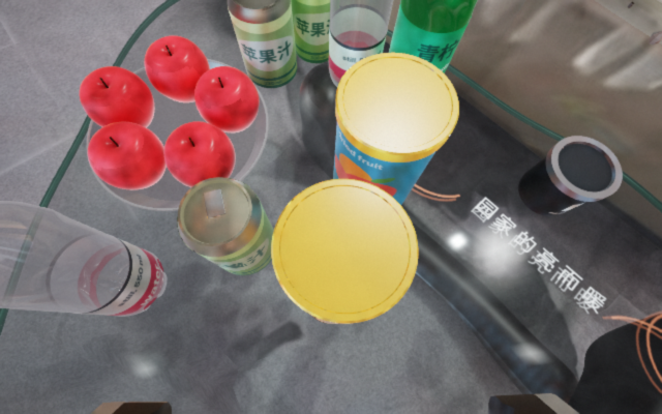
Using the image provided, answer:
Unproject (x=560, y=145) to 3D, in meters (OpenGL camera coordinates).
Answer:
(0.232, 0.062, -0.333)

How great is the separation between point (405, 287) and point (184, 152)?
25.8cm

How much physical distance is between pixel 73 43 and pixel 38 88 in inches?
6.43

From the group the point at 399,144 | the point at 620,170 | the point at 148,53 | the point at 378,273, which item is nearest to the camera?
the point at 378,273

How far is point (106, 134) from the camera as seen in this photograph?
12.71 inches

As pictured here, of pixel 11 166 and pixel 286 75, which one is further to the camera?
pixel 11 166

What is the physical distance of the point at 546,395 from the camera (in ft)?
0.255

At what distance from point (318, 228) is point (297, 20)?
0.325 meters

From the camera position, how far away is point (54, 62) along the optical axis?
91.1 centimetres

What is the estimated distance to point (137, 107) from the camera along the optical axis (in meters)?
0.355

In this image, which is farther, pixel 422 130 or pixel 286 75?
pixel 286 75

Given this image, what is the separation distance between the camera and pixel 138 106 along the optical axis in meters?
0.355

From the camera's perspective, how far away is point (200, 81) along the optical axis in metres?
0.349

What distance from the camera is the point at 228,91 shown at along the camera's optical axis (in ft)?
1.127

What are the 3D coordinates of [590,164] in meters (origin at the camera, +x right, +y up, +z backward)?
(0.259, 0.043, -0.330)

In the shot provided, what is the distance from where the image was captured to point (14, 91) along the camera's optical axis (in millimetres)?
877

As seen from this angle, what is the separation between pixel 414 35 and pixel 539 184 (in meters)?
0.204
